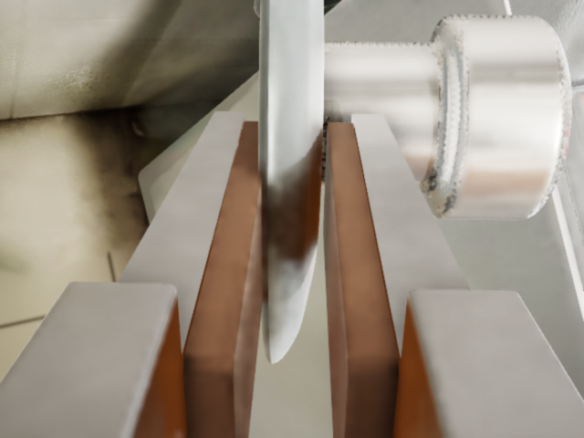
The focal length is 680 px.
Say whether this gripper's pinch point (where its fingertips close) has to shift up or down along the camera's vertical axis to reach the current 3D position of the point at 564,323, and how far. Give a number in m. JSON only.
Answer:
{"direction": "down", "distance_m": 0.068}

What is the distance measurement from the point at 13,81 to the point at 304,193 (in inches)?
40.85

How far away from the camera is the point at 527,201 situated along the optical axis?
0.09m

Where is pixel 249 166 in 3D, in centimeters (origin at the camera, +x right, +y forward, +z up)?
(-0.4, 6.8, 0.5)

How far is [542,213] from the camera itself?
0.41 m

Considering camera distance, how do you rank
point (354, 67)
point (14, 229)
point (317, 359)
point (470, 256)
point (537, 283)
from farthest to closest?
point (14, 229), point (317, 359), point (470, 256), point (537, 283), point (354, 67)

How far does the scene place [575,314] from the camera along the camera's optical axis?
40.1 cm

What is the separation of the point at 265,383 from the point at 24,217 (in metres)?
0.55

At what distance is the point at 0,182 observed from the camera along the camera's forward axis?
115.2 centimetres

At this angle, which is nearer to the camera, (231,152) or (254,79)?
(231,152)

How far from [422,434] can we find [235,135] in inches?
1.89

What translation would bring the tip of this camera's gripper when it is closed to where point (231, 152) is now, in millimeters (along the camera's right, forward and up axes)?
(-7, -15, 2)

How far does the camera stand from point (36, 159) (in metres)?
1.18

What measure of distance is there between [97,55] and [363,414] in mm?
1006

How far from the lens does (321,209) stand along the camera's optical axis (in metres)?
0.65

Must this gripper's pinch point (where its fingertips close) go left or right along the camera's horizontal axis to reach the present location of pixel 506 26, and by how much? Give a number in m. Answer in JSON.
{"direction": "right", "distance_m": 0.027}

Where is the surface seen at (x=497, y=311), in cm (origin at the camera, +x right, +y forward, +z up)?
(1.1, 3.6, -0.5)

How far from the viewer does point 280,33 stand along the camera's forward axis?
0.210 ft

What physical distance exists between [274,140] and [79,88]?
1108mm

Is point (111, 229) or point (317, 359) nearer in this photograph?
point (317, 359)

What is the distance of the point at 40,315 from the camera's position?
1.14 m

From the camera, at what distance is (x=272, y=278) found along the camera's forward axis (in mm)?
71

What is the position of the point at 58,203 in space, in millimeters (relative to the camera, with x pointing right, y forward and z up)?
(-406, 1185, 26)

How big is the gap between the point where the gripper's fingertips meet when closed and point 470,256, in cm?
40.9

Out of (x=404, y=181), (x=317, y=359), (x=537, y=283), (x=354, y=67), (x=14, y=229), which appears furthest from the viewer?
(x=14, y=229)

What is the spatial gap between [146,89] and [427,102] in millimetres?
1145

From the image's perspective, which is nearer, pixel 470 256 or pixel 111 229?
pixel 470 256
